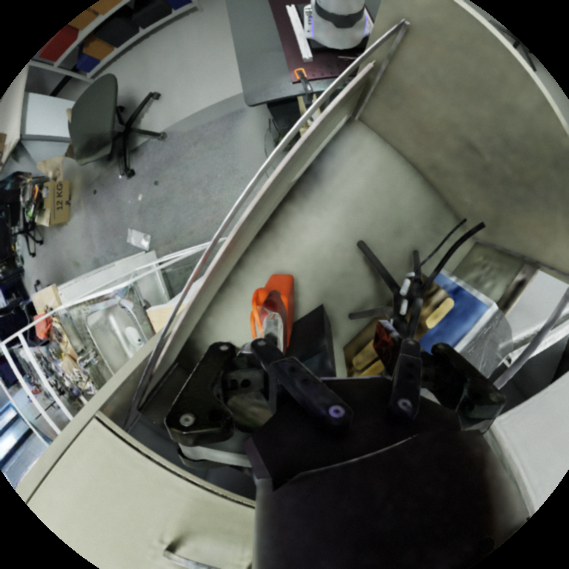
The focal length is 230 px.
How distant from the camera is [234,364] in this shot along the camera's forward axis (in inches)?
4.11

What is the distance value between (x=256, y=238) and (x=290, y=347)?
0.617 ft

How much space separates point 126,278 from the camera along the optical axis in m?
1.24

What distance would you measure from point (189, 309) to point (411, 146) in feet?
1.21

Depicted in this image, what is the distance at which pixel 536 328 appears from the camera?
197 mm

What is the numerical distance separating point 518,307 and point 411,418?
397mm

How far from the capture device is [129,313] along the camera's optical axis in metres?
0.66

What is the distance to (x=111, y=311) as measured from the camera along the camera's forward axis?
2.823 ft

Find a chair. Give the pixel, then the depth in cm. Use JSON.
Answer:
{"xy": [92, 125], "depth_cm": 81.5}

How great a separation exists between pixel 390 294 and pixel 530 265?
0.25m

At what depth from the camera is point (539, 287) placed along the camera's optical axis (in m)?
0.26

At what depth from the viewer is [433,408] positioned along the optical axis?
7.0 centimetres

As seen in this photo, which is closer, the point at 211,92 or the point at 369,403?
the point at 369,403

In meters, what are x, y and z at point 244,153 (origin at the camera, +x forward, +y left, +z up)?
(1.259, 0.241, 0.796)

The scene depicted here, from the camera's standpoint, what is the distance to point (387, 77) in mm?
155

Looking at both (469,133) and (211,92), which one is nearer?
(469,133)

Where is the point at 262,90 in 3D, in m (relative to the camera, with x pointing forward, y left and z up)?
(0.501, 0.062, 0.548)

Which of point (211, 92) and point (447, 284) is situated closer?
point (447, 284)
